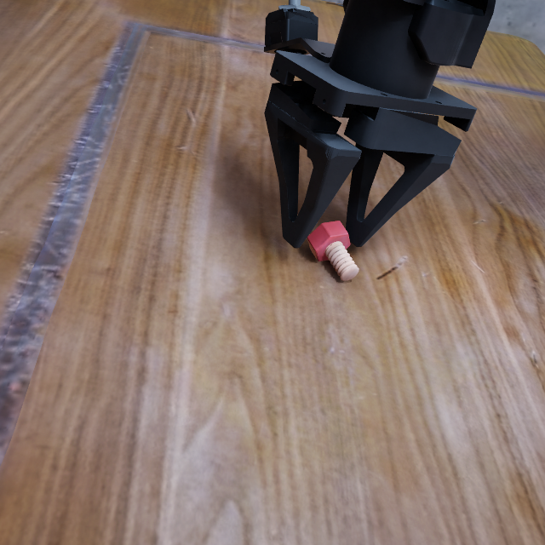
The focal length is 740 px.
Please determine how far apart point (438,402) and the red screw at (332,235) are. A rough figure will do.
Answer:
12 cm
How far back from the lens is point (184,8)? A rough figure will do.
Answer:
82 cm
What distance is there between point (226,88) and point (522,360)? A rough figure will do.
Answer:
37 cm
